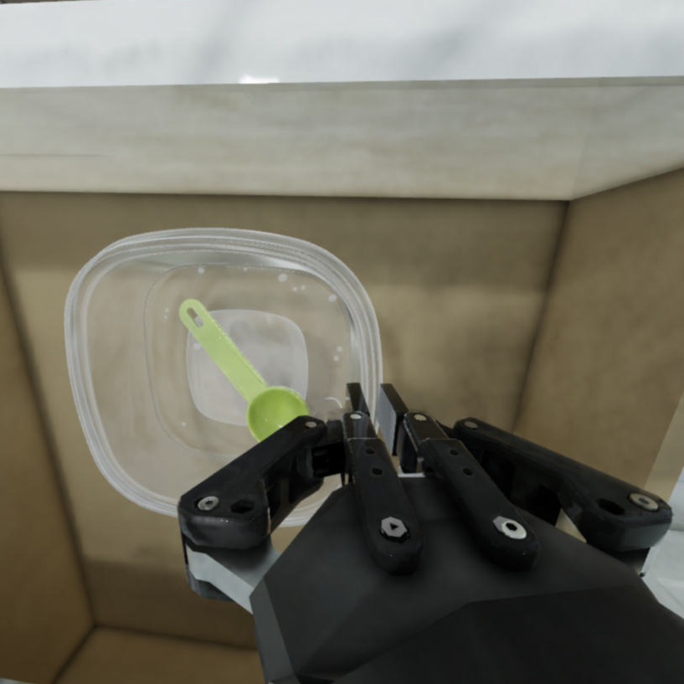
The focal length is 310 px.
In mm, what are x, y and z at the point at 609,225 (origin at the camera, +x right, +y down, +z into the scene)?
(145, -62, 185)

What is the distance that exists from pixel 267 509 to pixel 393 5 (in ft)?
0.414

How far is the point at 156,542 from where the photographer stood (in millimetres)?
310

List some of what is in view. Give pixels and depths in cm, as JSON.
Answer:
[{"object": "green measuring spoon", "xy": [283, 405], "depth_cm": 20.7}]

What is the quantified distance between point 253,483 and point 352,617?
4.0 cm

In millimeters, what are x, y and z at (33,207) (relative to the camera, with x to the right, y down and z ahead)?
(-245, -104, 233)

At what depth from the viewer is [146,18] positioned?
0.267ft

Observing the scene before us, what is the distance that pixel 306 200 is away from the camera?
0.225 meters

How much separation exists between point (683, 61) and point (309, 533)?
0.460 feet

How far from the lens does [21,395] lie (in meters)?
0.260

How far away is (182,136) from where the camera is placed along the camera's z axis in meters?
0.120

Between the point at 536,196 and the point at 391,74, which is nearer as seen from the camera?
the point at 391,74

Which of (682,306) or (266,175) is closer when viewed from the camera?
(682,306)

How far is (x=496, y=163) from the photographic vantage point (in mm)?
148

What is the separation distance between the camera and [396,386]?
25.6 cm

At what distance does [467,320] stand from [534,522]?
17.8 centimetres

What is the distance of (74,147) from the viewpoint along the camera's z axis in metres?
0.134

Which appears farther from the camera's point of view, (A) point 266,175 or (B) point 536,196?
(B) point 536,196
